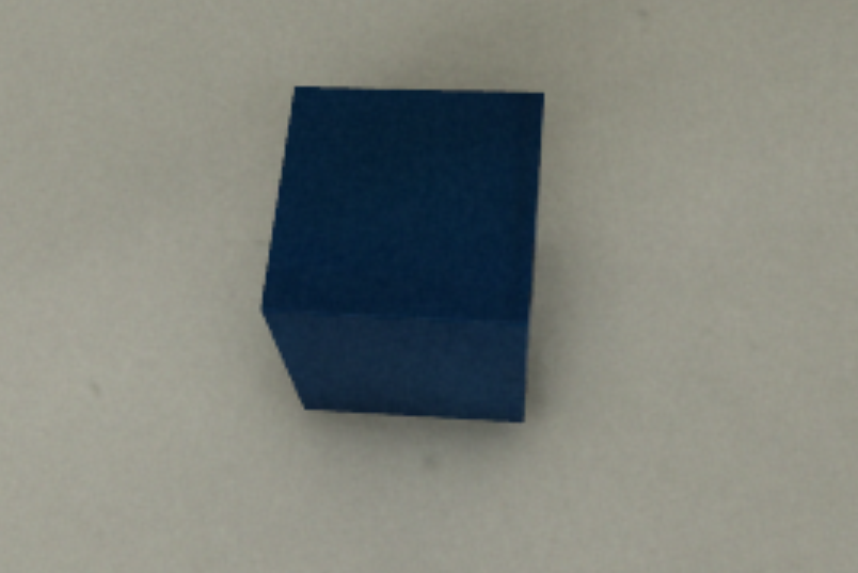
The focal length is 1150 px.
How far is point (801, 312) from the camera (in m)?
0.258
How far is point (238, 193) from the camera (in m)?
0.282
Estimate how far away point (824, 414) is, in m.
0.249
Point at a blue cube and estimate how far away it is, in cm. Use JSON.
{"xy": [401, 264], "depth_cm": 21.4}
